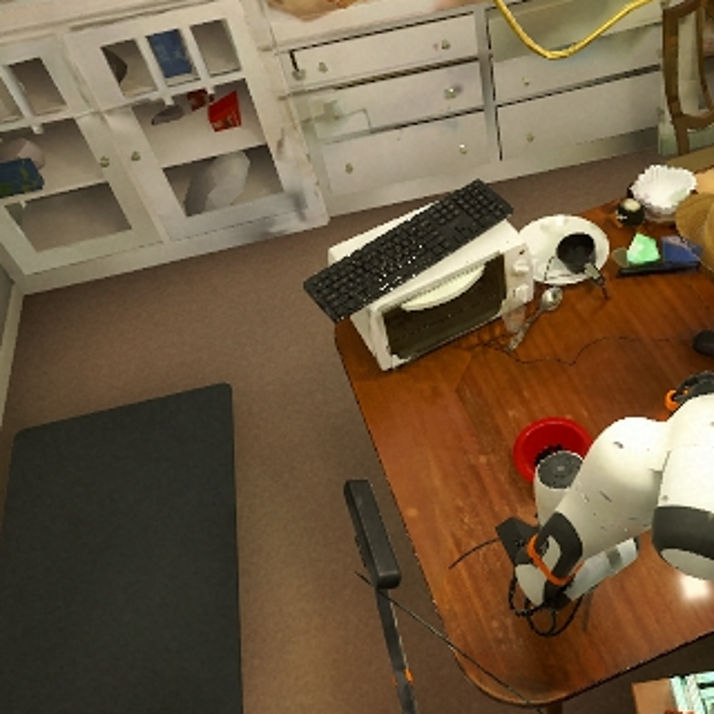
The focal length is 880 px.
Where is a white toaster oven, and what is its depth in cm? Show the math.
Pixel: (384, 329)
Edge pixels: (370, 351), (530, 252)
Size in pixels = √((530 − 370)² + (351 − 252)²) = 188 px
Physical size ≈ 38.7 cm
Depth = focal length × physical size ÷ size in pixels = 880 × 38.7 ÷ 188 = 181.1 cm
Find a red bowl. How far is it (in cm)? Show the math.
Pixel: (529, 447)
Edge pixels: (514, 461), (584, 428)
Size in pixels = √((584 − 514)² + (461 − 428)²) = 77 px
Physical size ≈ 14.8 cm
Depth = focal length × physical size ÷ size in pixels = 880 × 14.8 ÷ 77 = 169.1 cm
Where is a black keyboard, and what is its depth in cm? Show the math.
Pixel: (409, 257)
Edge pixels: (317, 304), (499, 195)
Size in pixels = √((499 − 317)² + (304 − 195)²) = 212 px
Physical size ≈ 45.2 cm
Depth = focal length × physical size ÷ size in pixels = 880 × 45.2 ÷ 212 = 187.6 cm
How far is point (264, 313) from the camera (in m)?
3.078
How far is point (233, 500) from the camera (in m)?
2.583
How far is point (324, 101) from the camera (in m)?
2.933
